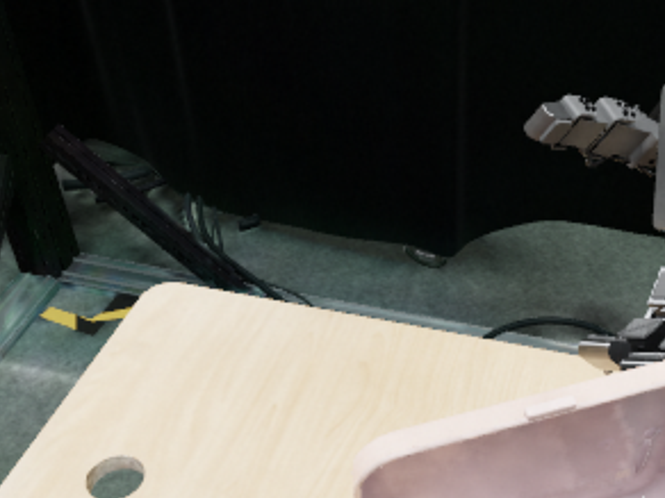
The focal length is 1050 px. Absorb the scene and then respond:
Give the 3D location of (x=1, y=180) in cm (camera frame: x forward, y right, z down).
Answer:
(182.0, -54.2, -10.9)

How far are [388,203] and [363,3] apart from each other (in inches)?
15.24

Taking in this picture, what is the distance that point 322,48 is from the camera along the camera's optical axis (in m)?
1.809

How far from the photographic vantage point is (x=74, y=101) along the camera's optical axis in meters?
2.262

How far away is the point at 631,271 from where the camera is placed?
1921mm

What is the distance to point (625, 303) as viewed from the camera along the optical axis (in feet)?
6.083

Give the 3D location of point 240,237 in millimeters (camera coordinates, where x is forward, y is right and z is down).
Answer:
(2085, -176, -20)

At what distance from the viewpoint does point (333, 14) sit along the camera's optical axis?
1.765 meters

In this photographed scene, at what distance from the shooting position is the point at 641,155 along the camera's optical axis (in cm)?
71.8

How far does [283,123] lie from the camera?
1957 millimetres

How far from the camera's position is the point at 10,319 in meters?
1.914

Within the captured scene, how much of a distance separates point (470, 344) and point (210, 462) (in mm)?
268

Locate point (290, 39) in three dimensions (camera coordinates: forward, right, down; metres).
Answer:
(1.838, -0.068, -0.354)

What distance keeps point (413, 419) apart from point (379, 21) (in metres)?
0.999

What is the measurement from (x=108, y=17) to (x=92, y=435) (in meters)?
1.254

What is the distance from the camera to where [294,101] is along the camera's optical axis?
191.1cm
